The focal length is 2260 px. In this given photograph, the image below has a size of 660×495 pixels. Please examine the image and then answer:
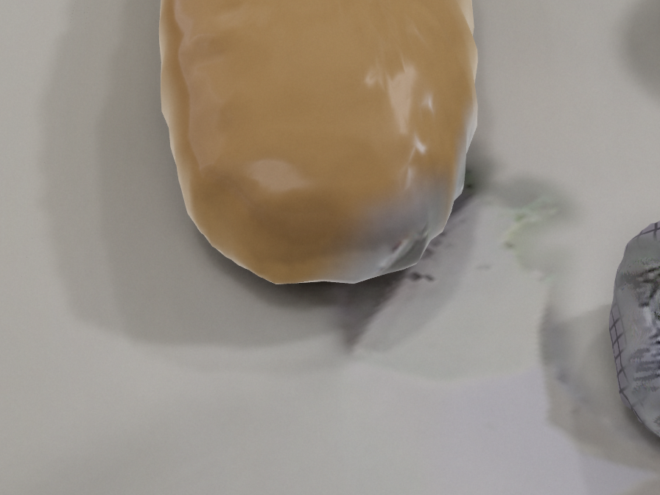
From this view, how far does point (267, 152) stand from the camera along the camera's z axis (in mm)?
653

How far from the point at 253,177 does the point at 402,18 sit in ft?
0.26

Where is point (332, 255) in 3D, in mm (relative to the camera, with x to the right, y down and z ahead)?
(1, 2, 653)

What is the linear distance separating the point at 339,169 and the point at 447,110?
44 mm

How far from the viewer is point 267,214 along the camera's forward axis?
0.65 metres

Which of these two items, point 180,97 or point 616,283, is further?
point 180,97

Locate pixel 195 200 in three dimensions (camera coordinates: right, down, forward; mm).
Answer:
(-39, -14, 662)

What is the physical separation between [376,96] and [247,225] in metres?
0.06

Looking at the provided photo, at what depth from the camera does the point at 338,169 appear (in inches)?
25.64

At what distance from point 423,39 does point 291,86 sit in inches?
1.91

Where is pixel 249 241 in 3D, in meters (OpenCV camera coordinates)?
(-0.023, -0.002, 0.655)

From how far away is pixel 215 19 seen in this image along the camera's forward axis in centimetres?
69.7

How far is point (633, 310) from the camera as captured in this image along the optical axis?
62.4cm

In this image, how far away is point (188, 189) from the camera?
2.195 ft

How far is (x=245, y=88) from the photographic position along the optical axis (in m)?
0.67

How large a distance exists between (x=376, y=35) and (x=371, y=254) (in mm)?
73

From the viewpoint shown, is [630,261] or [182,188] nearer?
[630,261]

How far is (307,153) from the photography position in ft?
2.14

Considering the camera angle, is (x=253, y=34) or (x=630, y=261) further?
(x=253, y=34)

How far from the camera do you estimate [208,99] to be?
0.67 m

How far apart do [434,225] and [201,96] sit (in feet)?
0.26
